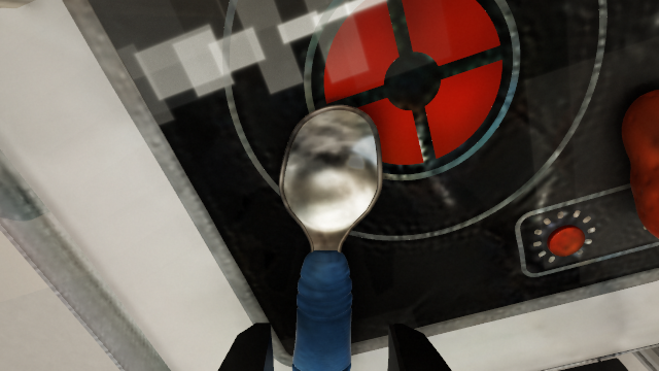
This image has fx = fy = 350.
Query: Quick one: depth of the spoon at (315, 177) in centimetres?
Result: 11.0 cm
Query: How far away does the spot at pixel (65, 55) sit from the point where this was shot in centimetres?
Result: 10.0 cm
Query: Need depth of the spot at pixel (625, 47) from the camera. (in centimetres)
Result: 9.7 cm
